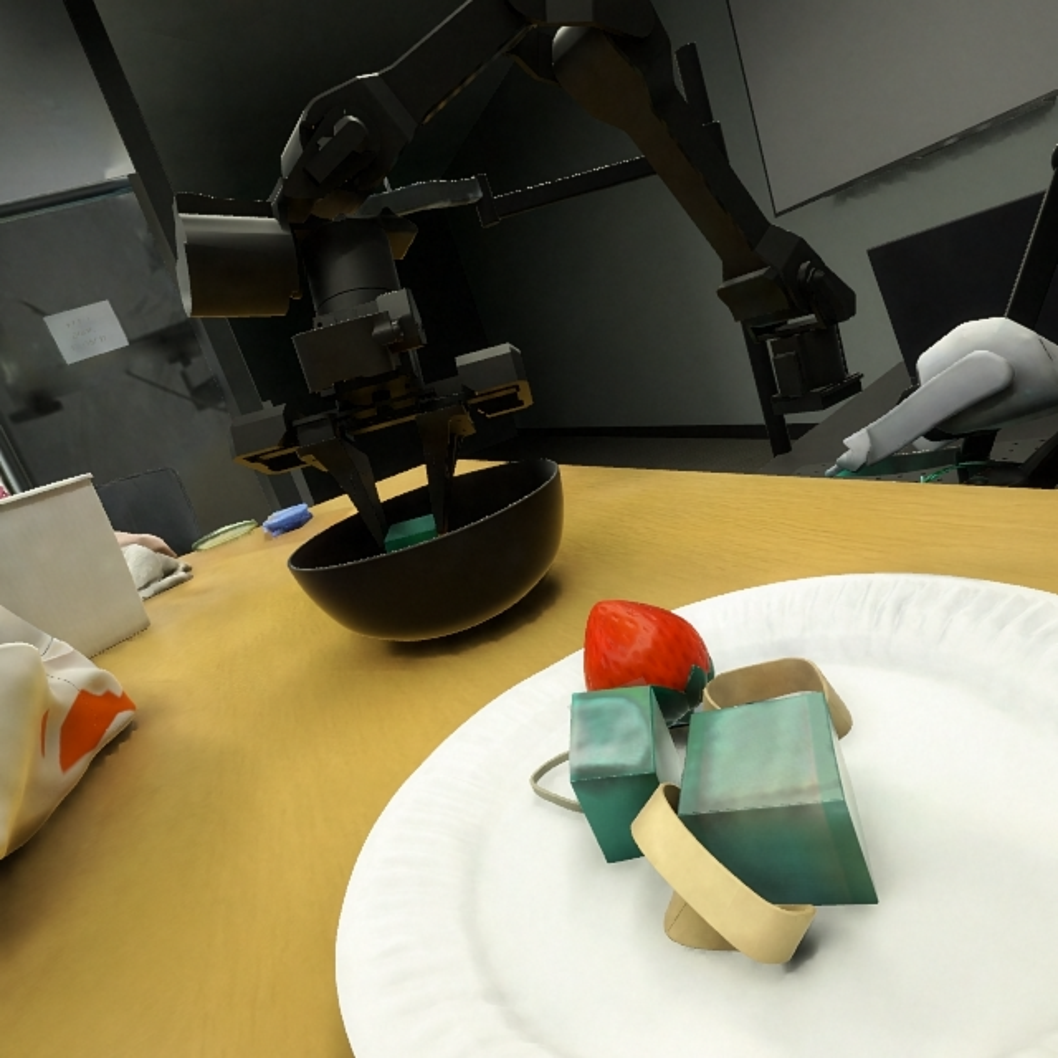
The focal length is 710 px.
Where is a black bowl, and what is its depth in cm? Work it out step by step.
Position in the image: (430, 586)
Edges: (317, 605), (563, 514)
Apparent size = √((563 - 317)² + (605 - 514)²) = 262 px
Actual size ≈ 14.4 cm
Distance from the camera = focal length · actual size / apparent size = 710 · 14.4 / 262 = 39.0 cm
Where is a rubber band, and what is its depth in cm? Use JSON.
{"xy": [690, 915], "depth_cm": 16.1}
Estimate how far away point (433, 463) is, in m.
0.435
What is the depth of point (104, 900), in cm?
26.1
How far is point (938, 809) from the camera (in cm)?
17.3
